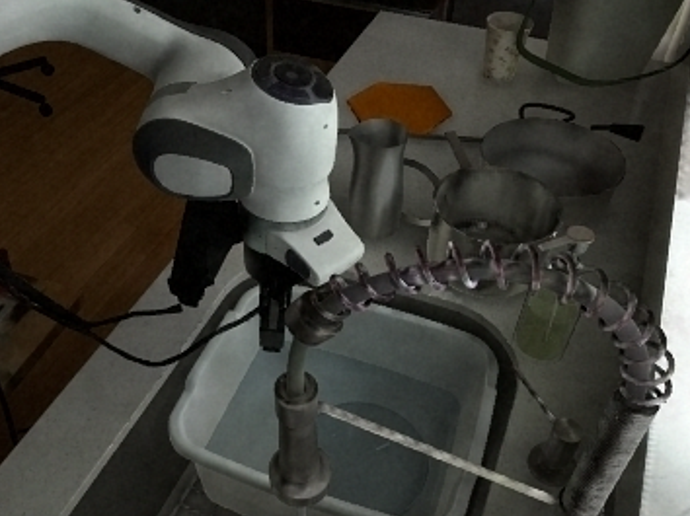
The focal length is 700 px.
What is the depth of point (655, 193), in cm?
111.7
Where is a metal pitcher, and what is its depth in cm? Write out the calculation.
Pixel: (381, 191)
Edges: (392, 120), (392, 235)
Span in pixels = 235 - 120 = 115 px
Physical span ≈ 17.0 cm
Depth = focal length * physical span / span in pixels = 700 * 17.0 / 115 = 103.5 cm
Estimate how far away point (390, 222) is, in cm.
102.7
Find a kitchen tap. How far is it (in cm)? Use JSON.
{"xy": [585, 485], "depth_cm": 49.6}
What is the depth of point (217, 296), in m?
0.965
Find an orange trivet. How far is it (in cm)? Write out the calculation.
Pixel: (398, 104)
Edges: (347, 100), (451, 113)
Span in pixels = sqrt((451 - 347)^2 + (113 - 100)^2) = 105 px
Physical span ≈ 19.6 cm
Depth = focal length * physical span / span in pixels = 700 * 19.6 / 105 = 130.7 cm
